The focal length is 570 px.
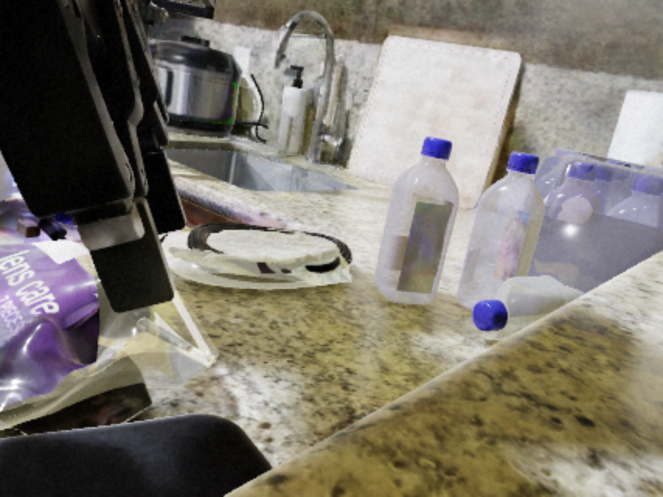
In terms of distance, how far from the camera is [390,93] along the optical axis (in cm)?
141.1

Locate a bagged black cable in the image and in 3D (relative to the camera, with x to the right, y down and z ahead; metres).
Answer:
(270, 264), at (-0.062, 0.017, 0.586)

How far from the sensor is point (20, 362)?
1.044ft

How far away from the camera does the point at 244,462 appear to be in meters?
0.239

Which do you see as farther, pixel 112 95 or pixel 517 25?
pixel 517 25

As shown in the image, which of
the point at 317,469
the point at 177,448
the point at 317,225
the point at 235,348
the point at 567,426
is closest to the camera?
the point at 317,469

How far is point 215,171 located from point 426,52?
2.188ft

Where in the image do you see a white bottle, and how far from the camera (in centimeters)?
[292,104], 155.7 centimeters

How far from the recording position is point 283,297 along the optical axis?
0.585 meters

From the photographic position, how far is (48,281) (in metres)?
0.379

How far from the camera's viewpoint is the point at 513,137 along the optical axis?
126.4 cm

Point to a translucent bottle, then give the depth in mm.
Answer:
[427, 218], 596 mm

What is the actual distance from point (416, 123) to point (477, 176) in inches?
8.09

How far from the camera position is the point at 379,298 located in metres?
0.630

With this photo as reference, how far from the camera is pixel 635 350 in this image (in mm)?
284

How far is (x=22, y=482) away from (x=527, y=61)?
124.9 centimetres

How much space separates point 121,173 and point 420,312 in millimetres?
485

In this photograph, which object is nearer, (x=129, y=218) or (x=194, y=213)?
(x=129, y=218)

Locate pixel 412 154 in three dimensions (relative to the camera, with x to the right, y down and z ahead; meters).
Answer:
(0.194, -0.225, 1.370)

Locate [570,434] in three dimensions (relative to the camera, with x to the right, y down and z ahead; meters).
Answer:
(0.082, 0.064, 0.195)
